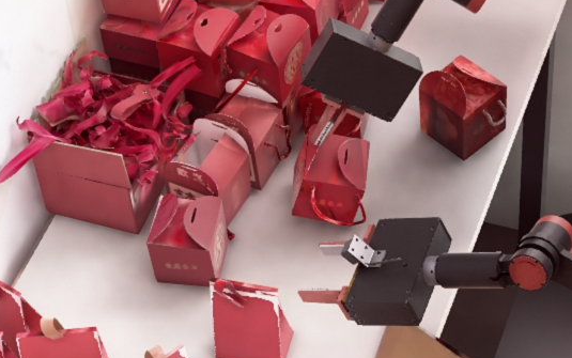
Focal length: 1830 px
the red patterned gift box at pixel column 468, row 94 to the point at column 168, row 209 dist: 0.5 metres
distance camera to the red patterned gift box at pixel column 468, row 94: 2.6 metres
the point at column 82, row 283 distance from lens: 2.6 metres
range to the point at column 153, row 254: 2.5 metres
the point at column 393, row 78 z distance from camera: 2.5 metres
